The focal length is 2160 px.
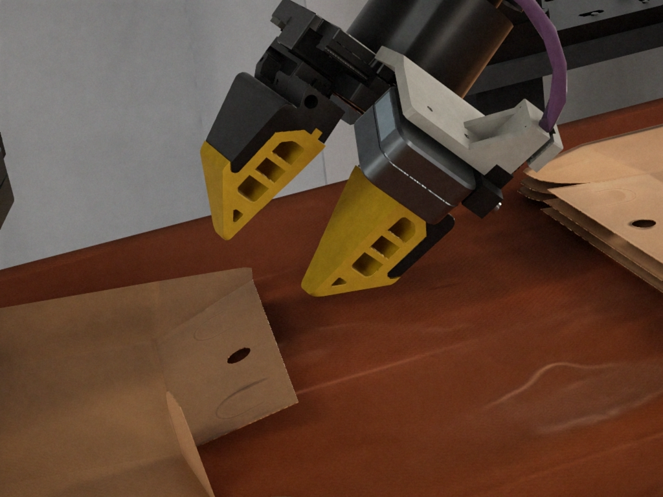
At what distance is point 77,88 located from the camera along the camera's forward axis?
241.0cm

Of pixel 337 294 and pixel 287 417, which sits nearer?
pixel 287 417

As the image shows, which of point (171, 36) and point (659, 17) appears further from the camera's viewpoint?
point (171, 36)

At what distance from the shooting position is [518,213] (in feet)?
3.329

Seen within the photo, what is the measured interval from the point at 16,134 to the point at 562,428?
1.657 meters

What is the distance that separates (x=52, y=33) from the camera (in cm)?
237.8

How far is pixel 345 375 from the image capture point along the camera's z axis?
2.869 ft

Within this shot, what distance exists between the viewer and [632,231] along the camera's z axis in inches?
37.14

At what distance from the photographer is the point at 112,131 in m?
2.443

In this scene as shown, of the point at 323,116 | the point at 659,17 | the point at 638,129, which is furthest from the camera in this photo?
the point at 659,17

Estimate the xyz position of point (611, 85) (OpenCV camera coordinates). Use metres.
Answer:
(0.199, -0.116, 1.537)

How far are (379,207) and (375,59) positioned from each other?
0.069 m

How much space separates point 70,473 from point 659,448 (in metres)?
0.221

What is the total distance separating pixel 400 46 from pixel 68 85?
155.3cm

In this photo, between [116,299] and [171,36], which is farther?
[171,36]

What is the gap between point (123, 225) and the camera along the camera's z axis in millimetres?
2484

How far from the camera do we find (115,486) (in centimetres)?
80.2

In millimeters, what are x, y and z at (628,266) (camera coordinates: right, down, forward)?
(128, 8, 932)

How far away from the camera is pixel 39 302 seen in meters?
0.958

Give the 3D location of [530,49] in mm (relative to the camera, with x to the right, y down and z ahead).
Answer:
(109, -109, 1179)

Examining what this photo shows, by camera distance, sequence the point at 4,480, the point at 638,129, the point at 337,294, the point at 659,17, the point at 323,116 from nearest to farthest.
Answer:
the point at 4,480, the point at 323,116, the point at 337,294, the point at 638,129, the point at 659,17

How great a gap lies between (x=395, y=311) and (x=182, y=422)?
0.575ft

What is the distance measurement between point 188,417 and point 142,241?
0.207 meters
